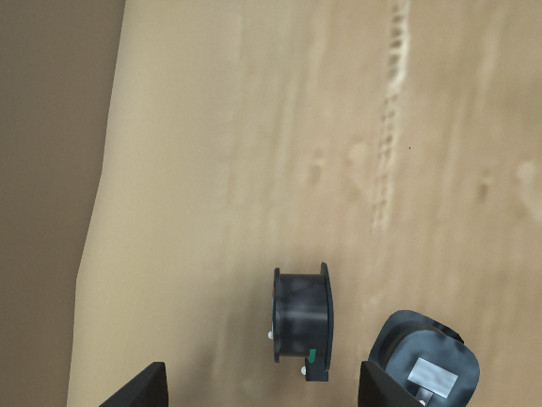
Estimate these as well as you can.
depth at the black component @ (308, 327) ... 156 millimetres
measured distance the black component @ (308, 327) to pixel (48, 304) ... 98 millimetres
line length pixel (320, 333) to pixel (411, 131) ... 90 millimetres
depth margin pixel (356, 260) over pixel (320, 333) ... 28 millimetres
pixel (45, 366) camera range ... 169 millimetres
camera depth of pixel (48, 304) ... 166 millimetres
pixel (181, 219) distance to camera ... 185 millimetres
